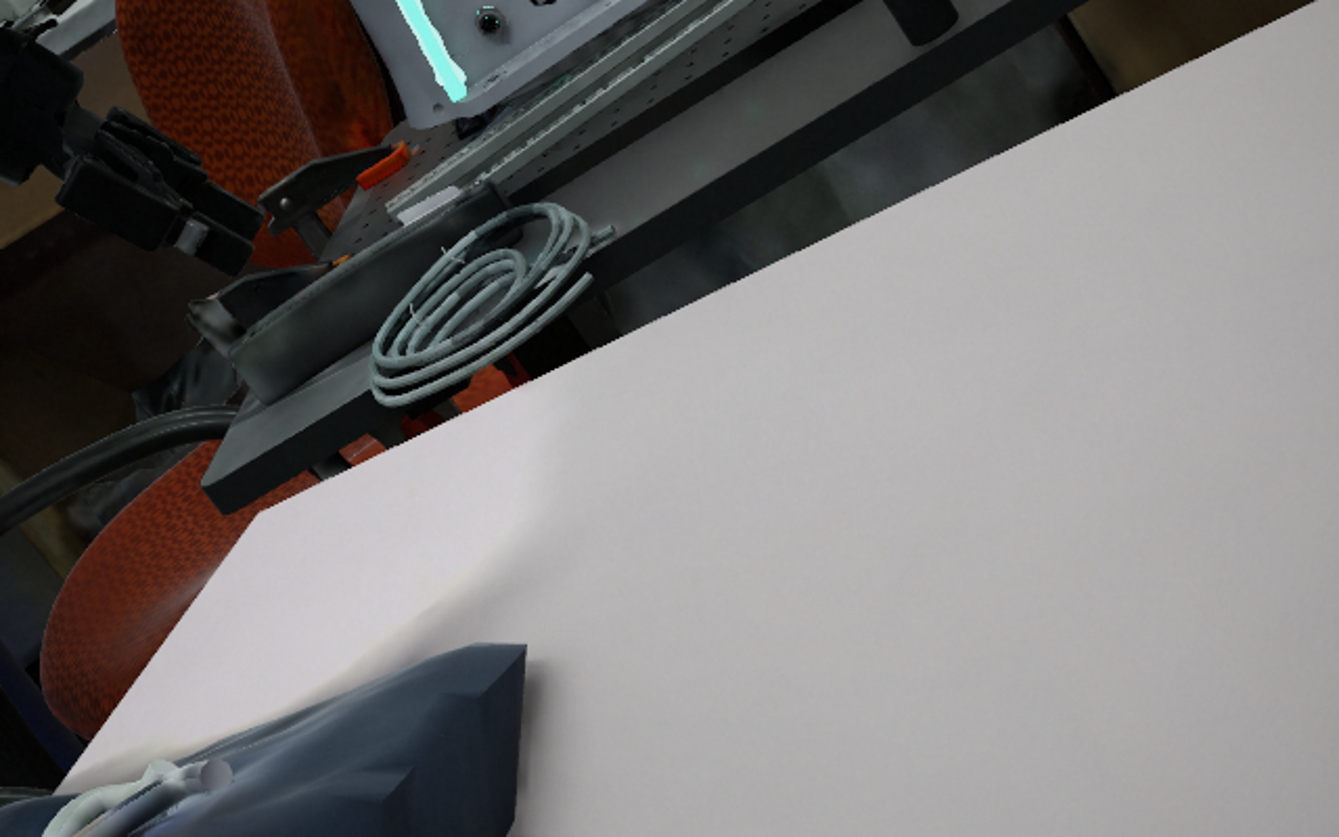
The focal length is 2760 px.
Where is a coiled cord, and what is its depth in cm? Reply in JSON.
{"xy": [400, 317], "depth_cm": 146.5}
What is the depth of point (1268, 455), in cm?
68.4
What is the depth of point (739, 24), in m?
1.580
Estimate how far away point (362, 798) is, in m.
0.701
